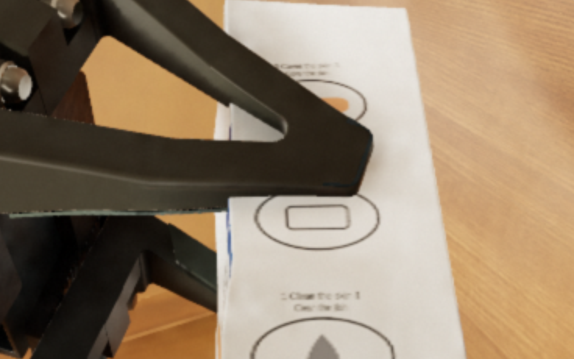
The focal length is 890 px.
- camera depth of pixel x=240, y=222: 15 cm
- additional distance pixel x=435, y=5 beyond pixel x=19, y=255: 23 cm
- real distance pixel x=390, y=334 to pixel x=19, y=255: 11 cm
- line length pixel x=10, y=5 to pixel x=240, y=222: 6 cm
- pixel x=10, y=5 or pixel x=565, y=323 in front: pixel x=10, y=5
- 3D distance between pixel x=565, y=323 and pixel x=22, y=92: 32 cm
